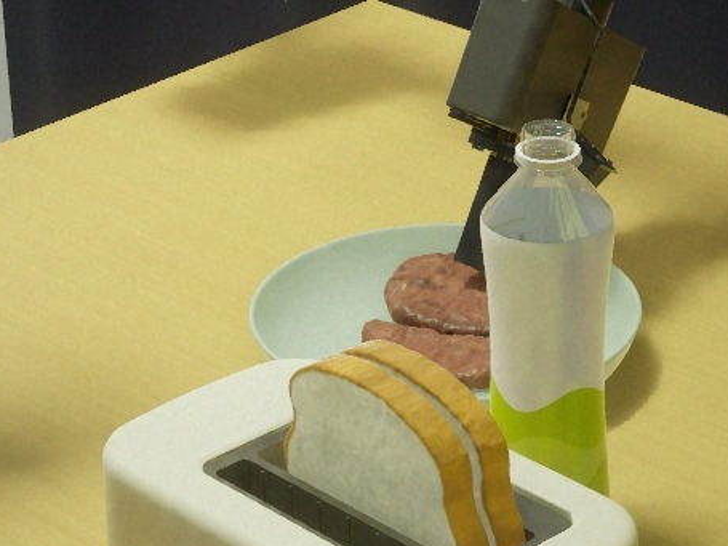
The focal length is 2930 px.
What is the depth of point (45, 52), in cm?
302.1
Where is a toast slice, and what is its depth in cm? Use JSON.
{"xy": [344, 433], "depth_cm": 116.5}
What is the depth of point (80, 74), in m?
2.995
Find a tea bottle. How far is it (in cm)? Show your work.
Pixel: (535, 277)
Endpoints: (488, 306), (606, 309)
Size in pixels = √((606 − 488)² + (309 − 306)²) = 118 px
Actual size ≈ 5.7 cm
Depth = focal length × actual size ÷ size in pixels = 2930 × 5.7 ÷ 118 = 141.5 cm
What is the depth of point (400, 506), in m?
1.154
